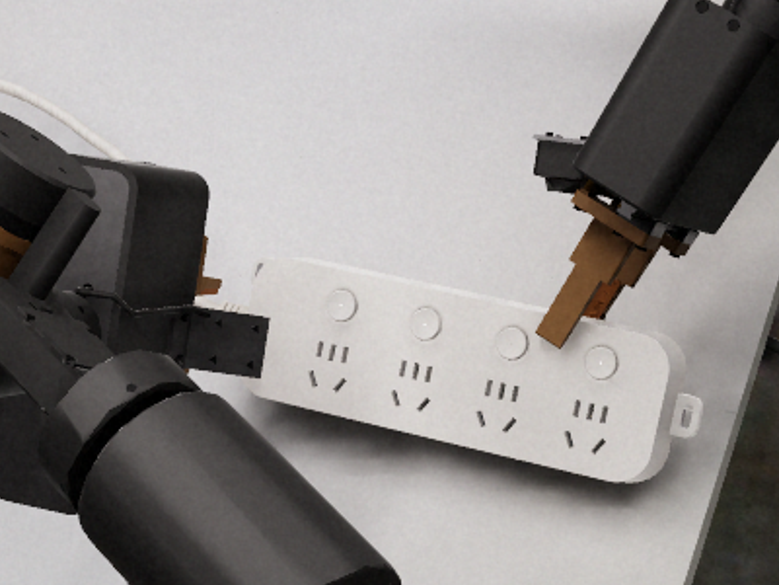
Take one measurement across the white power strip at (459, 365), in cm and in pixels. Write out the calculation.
True size ~ 6.9 cm
Edge pixels: (443, 440), (475, 292)
Size in the image = sqrt((475 - 443)**2 + (440 - 292)**2) = 151 px
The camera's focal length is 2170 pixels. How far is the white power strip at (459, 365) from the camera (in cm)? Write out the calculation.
Depth = focal length * true size / size in the image = 2170 * 6.9 / 151 = 99.2 cm
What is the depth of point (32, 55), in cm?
126.6
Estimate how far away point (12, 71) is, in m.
1.258
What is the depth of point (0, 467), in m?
0.887
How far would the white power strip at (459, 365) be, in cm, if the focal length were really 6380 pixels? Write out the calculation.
Depth = focal length * true size / size in the image = 6380 * 6.9 / 151 = 291.5 cm
